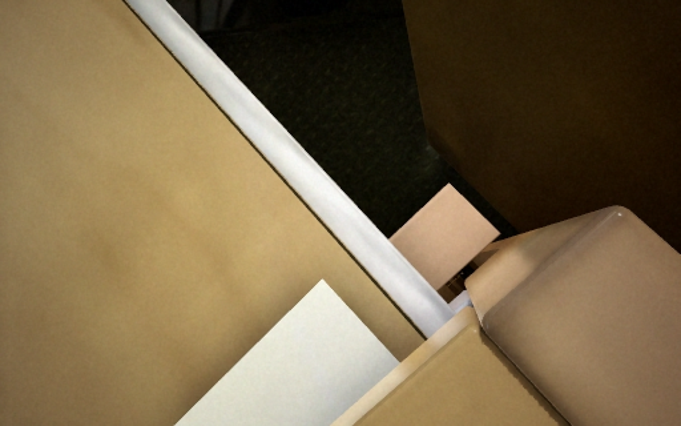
If I drew a straight line from the surface at 446,76 to the surface at 290,208, how long would it be? Round it. Answer: 29 cm
depth check: the surface at 587,19 beyond the surface at 303,385? Answer: yes
How distant is the surface at 587,19 from the surface at 623,362? Round it. Answer: 16 cm
quick check: the surface at 446,76 or the surface at 623,362 closer to cam? Answer: the surface at 623,362
How far is the surface at 303,385 to the surface at 21,422? Round it. Answer: 8 cm
Camera-to-surface at 290,208 range? Round it. Answer: 9 cm
Work out how far the surface at 15,372 is from the camera's viewpoint. Round it. Answer: 11 cm
